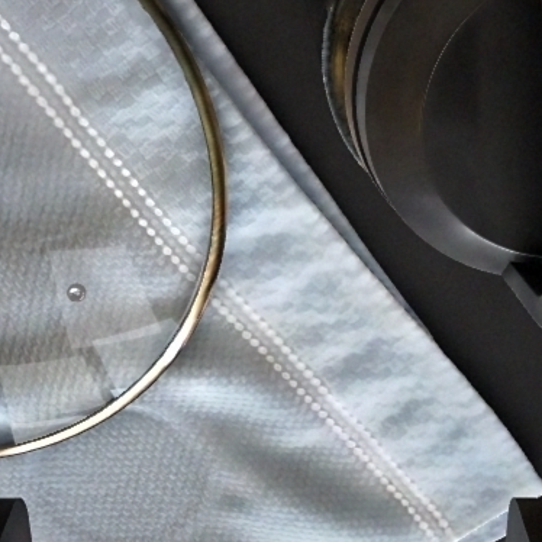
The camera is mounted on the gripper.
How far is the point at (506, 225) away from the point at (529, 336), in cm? 30.5 cm
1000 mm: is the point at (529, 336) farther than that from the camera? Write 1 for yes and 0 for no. 0
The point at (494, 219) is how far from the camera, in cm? 20.4 cm
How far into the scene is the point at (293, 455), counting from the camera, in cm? 51.5 cm
